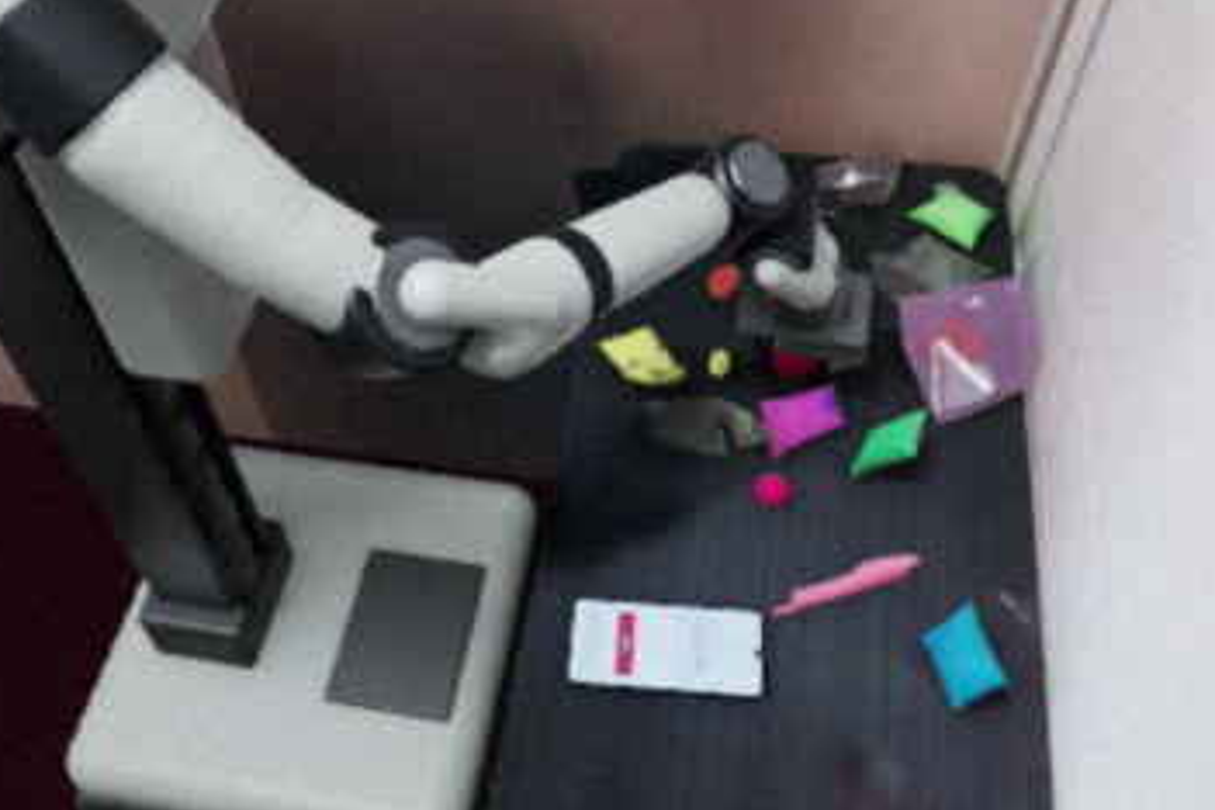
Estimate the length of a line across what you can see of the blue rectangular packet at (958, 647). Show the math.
Physical span ≈ 5.7 cm
Endpoints: (946, 619), (980, 695)
Apparent span = √((980 - 946)² + (695 - 619)²) = 83 px
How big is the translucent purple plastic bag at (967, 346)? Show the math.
Physical span ≈ 10.3 cm
Endpoints: (910, 364), (1034, 327)
Apparent span = √((1034 - 910)² + (364 - 327)²) = 129 px
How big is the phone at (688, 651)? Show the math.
Physical span ≈ 14.4 cm
Endpoints: (568, 642), (764, 657)
Apparent span = √((764 - 568)² + (657 - 642)²) = 197 px
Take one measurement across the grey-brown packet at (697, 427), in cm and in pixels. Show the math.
Physical span ≈ 11.0 cm
Endpoints: (633, 427), (768, 427)
Apparent span = 768 - 633 = 135 px
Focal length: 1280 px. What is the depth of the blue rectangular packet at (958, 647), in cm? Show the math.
Depth = focal length · physical span / apparent span = 1280 · 5.7 / 83 = 87.9 cm
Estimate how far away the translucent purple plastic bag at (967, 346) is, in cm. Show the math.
Depth = focal length · physical span / apparent span = 1280 · 10.3 / 129 = 102.2 cm
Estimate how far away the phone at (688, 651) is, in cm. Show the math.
Depth = focal length · physical span / apparent span = 1280 · 14.4 / 197 = 93.6 cm
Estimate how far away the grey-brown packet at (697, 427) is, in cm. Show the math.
Depth = focal length · physical span / apparent span = 1280 · 11.0 / 135 = 104.3 cm
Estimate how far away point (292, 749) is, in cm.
143.4
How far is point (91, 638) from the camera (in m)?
1.766
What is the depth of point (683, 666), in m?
0.936
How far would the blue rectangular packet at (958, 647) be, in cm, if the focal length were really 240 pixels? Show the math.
Depth = focal length · physical span / apparent span = 240 · 5.7 / 83 = 16.5 cm
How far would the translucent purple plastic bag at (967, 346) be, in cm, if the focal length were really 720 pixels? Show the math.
Depth = focal length · physical span / apparent span = 720 · 10.3 / 129 = 57.5 cm
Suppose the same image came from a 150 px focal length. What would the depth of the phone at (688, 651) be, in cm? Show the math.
Depth = focal length · physical span / apparent span = 150 · 14.4 / 197 = 11.0 cm
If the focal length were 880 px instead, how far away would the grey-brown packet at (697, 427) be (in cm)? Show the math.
Depth = focal length · physical span / apparent span = 880 · 11.0 / 135 = 71.7 cm
